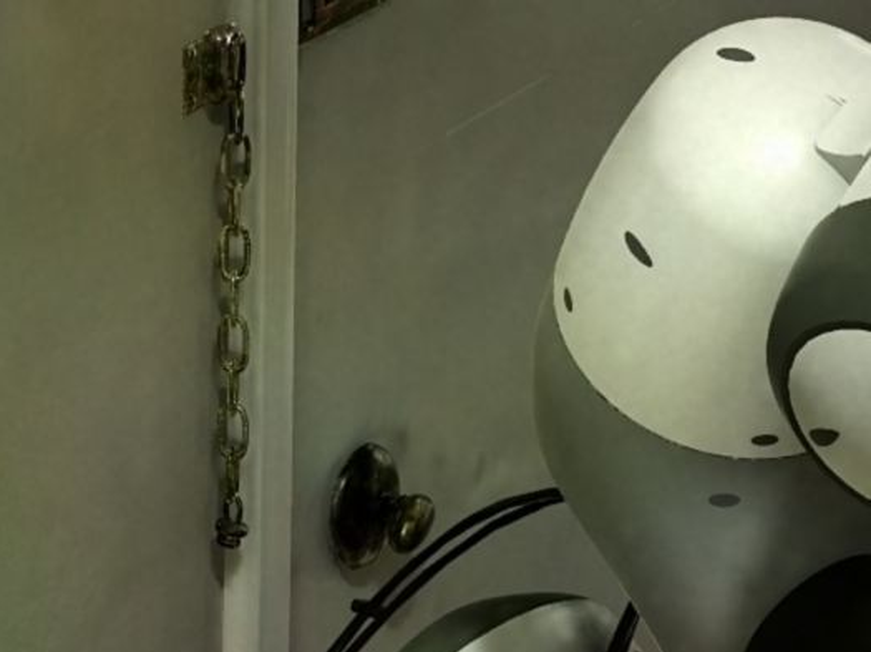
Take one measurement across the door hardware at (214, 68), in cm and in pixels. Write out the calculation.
True size ≈ 3.1 cm
Edge pixels: (214, 26), (214, 105)
Apparent size = 105 − 26 = 79 px
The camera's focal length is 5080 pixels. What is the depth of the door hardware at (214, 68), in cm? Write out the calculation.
Distance from the camera = focal length × true size ÷ apparent size = 5080 × 3.1 ÷ 79 = 199.3 cm
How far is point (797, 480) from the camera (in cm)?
156.0
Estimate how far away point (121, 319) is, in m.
1.94
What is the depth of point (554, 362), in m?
1.57
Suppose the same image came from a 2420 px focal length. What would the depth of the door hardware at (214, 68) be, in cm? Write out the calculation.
Distance from the camera = focal length × true size ÷ apparent size = 2420 × 3.1 ÷ 79 = 95.0 cm
